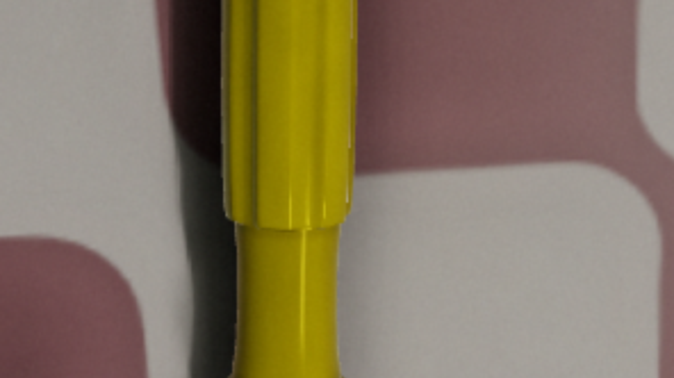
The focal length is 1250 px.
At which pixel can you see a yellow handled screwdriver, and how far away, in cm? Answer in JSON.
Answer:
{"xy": [285, 99], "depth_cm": 15.5}

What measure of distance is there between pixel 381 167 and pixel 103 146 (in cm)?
3.9

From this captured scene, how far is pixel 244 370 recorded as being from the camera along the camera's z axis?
6.58 inches

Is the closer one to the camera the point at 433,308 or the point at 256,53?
the point at 256,53

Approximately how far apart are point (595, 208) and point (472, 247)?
0.018m

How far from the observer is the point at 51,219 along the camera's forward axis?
0.176m

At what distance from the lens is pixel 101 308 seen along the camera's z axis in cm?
17.9

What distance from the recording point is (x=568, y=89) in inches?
6.86

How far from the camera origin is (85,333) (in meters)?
0.180

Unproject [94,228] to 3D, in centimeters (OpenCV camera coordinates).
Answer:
(-3.5, 0.6, 17.7)

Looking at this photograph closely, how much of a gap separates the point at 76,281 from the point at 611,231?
7.7cm

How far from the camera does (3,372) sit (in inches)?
7.11

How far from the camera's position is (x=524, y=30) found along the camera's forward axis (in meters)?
0.172

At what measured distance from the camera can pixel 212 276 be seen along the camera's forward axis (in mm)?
179

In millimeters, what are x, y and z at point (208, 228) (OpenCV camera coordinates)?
(-18, 6, 177)
